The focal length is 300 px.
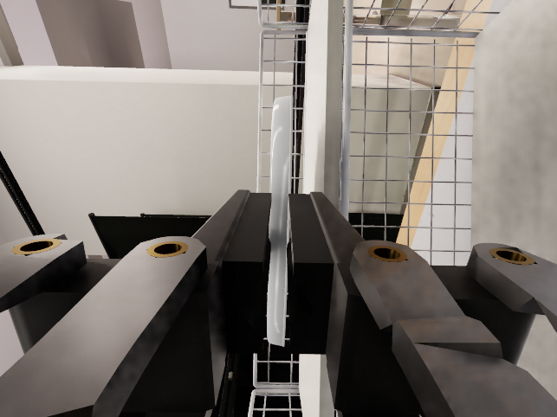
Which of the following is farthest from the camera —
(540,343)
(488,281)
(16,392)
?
(540,343)

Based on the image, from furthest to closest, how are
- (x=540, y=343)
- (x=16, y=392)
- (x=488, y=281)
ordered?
(x=540, y=343) → (x=488, y=281) → (x=16, y=392)

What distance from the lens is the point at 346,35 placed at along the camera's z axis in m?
0.18

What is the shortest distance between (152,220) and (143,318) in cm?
143.7

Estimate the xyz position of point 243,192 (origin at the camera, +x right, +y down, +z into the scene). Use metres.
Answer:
(-0.011, -0.004, 0.102)

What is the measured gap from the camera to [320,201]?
0.09 meters

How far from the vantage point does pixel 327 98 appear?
182 millimetres

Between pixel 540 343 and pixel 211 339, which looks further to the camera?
pixel 540 343

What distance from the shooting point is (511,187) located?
0.27 m

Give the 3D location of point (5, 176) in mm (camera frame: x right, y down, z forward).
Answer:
(-1029, -108, 1186)

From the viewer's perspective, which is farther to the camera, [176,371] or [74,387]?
[176,371]

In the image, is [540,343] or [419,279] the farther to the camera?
[540,343]

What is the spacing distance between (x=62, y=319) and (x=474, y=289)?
0.178 ft

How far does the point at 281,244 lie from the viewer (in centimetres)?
11.0

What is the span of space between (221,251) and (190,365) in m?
0.02

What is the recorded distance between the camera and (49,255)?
0.04 meters

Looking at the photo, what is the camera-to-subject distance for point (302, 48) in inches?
37.48

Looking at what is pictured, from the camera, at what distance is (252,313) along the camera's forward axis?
6.3 centimetres

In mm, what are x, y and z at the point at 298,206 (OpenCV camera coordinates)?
(6, 0, 91)

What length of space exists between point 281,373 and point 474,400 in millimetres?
1255

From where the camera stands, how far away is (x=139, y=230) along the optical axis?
1.39 meters

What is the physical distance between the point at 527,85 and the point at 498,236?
13.4 cm

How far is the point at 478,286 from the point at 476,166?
335 mm
